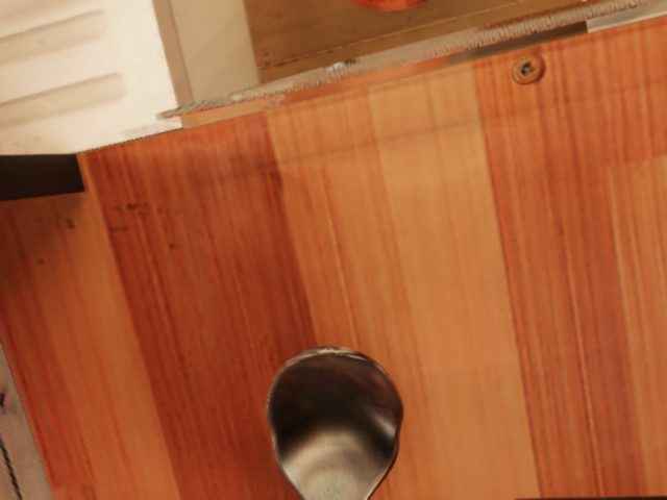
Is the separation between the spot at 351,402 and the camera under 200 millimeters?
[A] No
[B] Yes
[B] Yes
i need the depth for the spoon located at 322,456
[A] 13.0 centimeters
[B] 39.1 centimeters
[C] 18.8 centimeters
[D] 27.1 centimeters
[A] 13.0 centimeters
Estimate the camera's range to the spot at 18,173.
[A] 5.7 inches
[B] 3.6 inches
[A] 5.7 inches
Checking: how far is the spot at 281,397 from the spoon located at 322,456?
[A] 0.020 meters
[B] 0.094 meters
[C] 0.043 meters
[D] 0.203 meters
[A] 0.020 meters
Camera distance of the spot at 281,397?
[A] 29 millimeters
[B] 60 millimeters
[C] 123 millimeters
[C] 123 millimeters
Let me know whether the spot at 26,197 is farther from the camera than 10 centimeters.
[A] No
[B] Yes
[B] Yes
